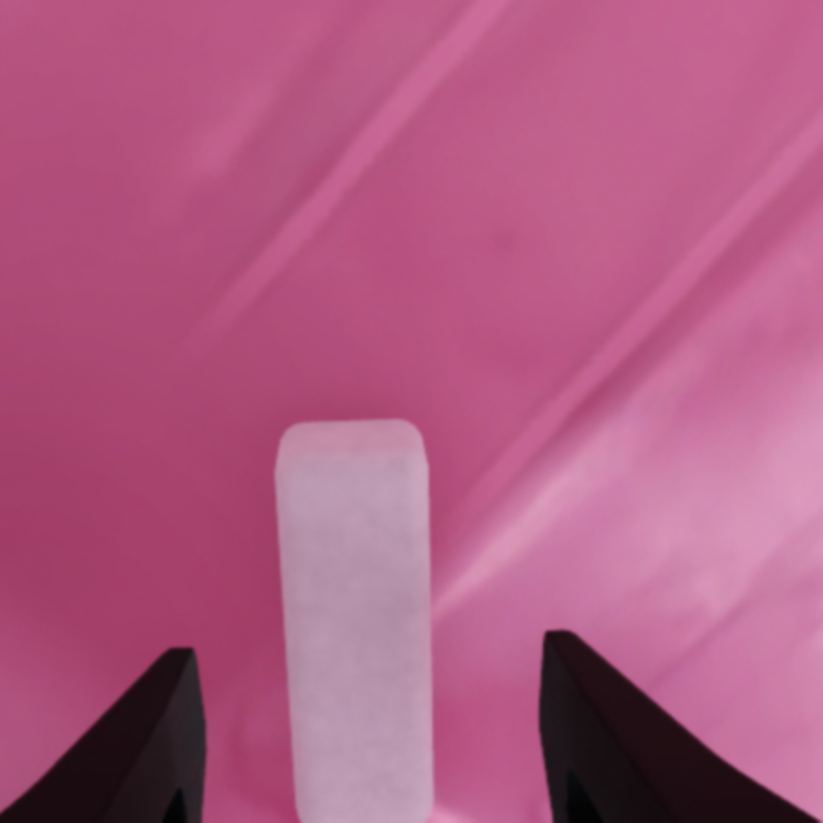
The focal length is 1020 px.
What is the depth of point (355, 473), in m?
0.109
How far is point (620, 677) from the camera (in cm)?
9.6
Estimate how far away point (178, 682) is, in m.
0.100
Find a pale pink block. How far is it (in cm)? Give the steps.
Position in the image: (381, 610)
Edges: (283, 623), (430, 620)
Size in the image = sqrt((430 - 283)^2 + (623 - 620)^2) = 147 px
True size ≈ 1.7 cm
Distance from the camera = focal length * true size / size in the image = 1020 * 1.7 / 147 = 11.8 cm
